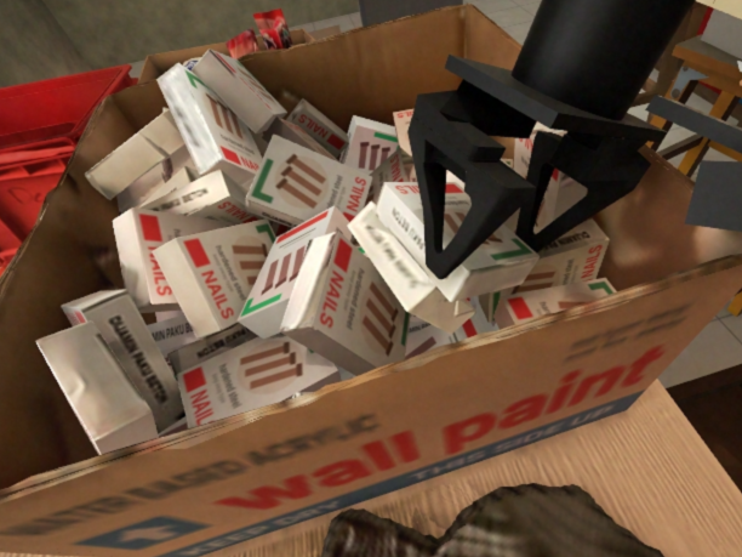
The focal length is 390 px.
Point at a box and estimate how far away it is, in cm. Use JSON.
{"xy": [209, 284], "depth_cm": 26.3}
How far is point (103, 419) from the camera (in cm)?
18.2
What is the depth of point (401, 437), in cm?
22.2
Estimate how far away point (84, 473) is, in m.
0.151
